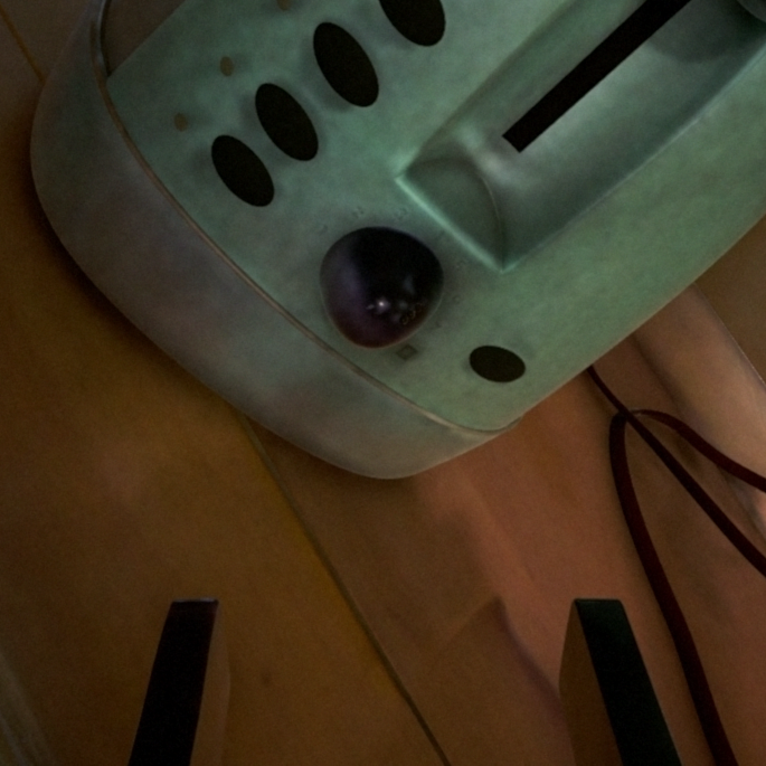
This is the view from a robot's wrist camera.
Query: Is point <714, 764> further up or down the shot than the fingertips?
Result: In the shot, point <714, 764> appears further down.
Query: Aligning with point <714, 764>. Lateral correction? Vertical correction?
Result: 11.8 centimetres to the right and 17.0 centimetres down.
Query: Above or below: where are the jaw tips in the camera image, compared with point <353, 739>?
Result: In the camera image, the jaw tips are above point <353, 739>.
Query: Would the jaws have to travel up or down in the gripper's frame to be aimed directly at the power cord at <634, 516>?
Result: In gripper coordinates, the vertical direction toward the power cord at <634, 516> is down.
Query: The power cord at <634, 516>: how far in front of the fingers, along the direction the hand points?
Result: 16.0 centimetres or so.
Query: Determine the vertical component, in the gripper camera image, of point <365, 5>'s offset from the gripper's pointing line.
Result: About 8.2 centimetres up.
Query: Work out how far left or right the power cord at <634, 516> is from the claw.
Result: For the power cord at <634, 516>: 10.6 centimetres to the right.
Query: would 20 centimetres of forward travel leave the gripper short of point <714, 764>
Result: nope
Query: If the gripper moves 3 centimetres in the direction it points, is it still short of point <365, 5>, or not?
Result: yep
